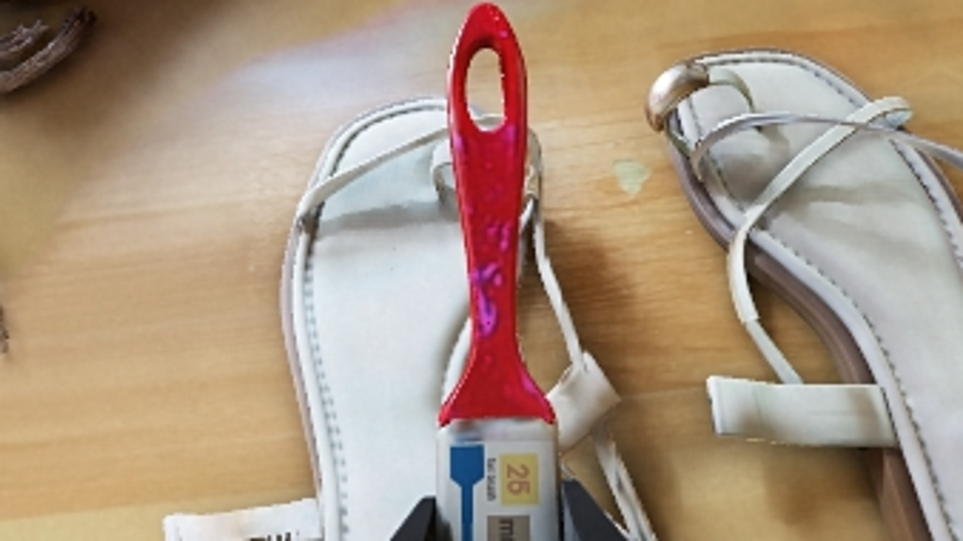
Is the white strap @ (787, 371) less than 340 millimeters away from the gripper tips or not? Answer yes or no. Yes
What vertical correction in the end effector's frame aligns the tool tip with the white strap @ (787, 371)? Down by 29 millimeters
